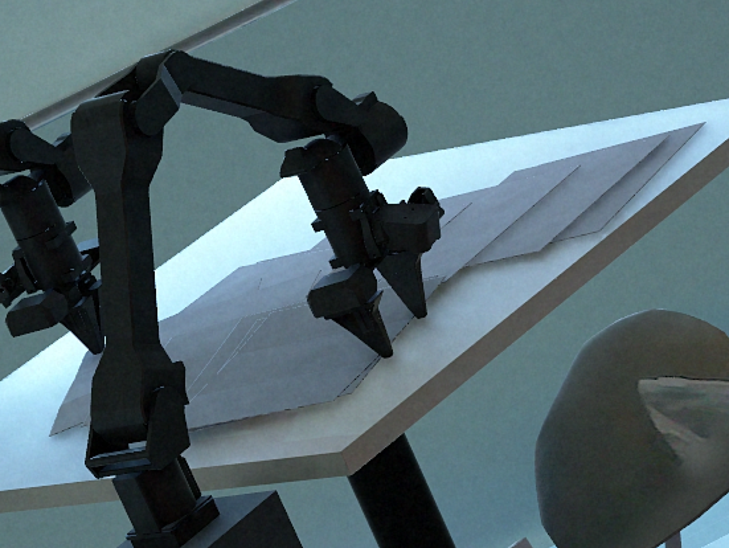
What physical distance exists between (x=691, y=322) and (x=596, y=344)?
0.347ft

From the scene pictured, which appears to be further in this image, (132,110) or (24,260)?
(24,260)

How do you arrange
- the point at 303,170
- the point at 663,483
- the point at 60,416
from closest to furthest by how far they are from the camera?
the point at 663,483, the point at 303,170, the point at 60,416

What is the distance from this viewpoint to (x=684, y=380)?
3.547 metres

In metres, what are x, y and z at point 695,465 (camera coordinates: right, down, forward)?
(0.297, 0.172, 3.481)

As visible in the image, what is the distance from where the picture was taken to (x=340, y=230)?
374.8cm

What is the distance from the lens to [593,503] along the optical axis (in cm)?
351.3

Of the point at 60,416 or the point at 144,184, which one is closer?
the point at 144,184

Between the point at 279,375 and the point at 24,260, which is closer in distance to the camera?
the point at 279,375

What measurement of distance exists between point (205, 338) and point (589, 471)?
2.124ft

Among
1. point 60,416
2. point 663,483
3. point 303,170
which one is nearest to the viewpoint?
point 663,483

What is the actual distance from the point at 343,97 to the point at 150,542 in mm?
499

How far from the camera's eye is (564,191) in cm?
404.6

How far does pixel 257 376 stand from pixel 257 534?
37.5 cm

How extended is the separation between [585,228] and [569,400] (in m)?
0.324

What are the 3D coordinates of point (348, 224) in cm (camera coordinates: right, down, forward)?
(-1.5, -4.8, 374.4)

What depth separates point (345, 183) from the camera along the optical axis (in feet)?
12.260

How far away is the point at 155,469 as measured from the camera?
3478 millimetres

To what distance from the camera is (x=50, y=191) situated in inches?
165.55

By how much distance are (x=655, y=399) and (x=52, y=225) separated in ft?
2.879

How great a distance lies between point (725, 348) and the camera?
3549mm

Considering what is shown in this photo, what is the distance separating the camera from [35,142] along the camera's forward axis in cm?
415.0

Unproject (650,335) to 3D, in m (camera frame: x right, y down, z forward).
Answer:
(0.266, 0.057, 3.601)
